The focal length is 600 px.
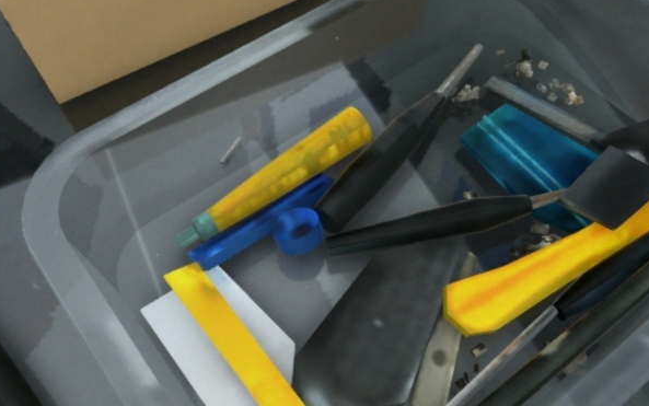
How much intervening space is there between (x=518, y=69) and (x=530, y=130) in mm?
27

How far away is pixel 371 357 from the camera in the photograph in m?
0.148

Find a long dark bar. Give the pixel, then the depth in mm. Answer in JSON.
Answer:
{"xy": [546, 359], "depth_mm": 143}

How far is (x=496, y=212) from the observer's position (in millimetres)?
164

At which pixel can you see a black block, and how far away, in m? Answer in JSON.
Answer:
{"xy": [636, 172], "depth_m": 0.164}

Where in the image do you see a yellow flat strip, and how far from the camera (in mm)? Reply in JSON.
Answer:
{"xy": [256, 380], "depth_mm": 143}

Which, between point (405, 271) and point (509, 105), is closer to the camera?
point (405, 271)

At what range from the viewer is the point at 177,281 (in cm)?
15.9

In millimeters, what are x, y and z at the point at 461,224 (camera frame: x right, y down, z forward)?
(37, 6, 164)

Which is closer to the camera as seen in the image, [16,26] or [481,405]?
[481,405]

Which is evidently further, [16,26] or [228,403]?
[16,26]

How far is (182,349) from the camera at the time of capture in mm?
153

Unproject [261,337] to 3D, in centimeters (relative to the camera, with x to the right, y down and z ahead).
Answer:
(-1.6, 3.5, 15.4)

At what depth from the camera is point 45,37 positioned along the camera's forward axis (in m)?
0.178

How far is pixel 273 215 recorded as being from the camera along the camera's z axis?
0.551 feet

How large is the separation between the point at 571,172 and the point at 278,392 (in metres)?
0.106

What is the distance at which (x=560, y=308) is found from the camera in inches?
6.00

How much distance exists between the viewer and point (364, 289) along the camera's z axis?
0.516 feet

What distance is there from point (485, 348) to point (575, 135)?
78 millimetres
